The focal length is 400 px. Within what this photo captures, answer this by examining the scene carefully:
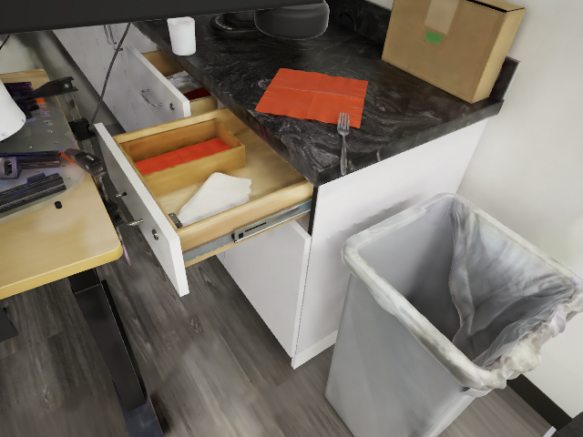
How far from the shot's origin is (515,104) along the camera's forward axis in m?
1.03

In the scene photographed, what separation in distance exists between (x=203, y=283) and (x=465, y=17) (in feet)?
4.12

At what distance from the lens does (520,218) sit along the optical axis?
1135 mm

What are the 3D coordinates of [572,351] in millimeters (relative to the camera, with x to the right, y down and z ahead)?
(800, 380, 1149)

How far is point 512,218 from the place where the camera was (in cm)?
115.5

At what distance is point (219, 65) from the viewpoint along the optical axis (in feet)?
3.62

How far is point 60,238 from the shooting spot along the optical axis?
0.58 meters

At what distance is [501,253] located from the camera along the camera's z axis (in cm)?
91.5

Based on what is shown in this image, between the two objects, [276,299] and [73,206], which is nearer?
[73,206]

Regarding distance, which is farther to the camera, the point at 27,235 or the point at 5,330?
the point at 27,235

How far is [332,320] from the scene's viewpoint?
4.320 ft

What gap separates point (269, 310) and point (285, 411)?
31.6 cm

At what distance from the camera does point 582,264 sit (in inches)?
40.87

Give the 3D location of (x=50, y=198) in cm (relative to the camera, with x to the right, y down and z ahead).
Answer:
(-37.3, -3.2, 62.5)

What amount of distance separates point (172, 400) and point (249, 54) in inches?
42.95

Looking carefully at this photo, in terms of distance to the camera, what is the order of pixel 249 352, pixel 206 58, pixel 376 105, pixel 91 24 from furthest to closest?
pixel 249 352 > pixel 206 58 > pixel 376 105 > pixel 91 24

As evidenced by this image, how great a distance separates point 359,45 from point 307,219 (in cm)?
65.4
